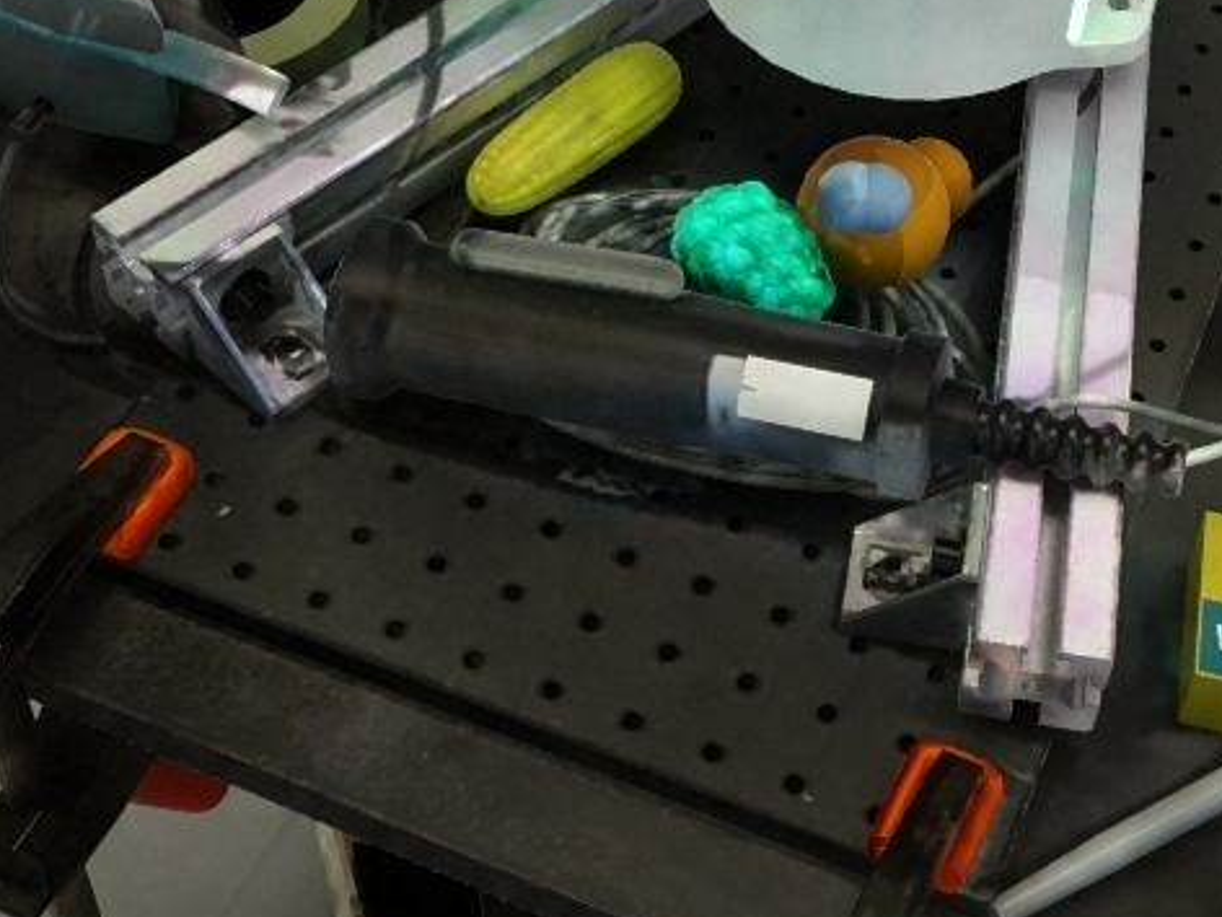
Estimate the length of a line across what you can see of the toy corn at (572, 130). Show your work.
Real size ≈ 2.9 cm
Edges: (548, 96), (597, 165)
Apparent size = √((597 − 548)² + (165 − 96)²) = 85 px
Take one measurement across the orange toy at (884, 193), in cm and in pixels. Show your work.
Real size ≈ 5.0 cm
Edges: (884, 137), (884, 286)
Apparent size = 286 − 137 = 149 px
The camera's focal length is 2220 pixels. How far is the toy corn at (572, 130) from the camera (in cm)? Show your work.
Depth = focal length × real size ÷ apparent size = 2220 × 2.9 ÷ 85 = 75.7 cm
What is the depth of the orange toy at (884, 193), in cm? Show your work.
Depth = focal length × real size ÷ apparent size = 2220 × 5.0 ÷ 149 = 74.5 cm
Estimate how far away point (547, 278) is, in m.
0.68
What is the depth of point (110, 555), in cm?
66.1
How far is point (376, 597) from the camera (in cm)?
66.1
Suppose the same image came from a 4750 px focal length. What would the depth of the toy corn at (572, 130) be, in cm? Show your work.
Depth = focal length × real size ÷ apparent size = 4750 × 2.9 ÷ 85 = 162.1 cm
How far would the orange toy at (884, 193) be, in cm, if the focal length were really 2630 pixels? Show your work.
Depth = focal length × real size ÷ apparent size = 2630 × 5.0 ÷ 149 = 88.3 cm
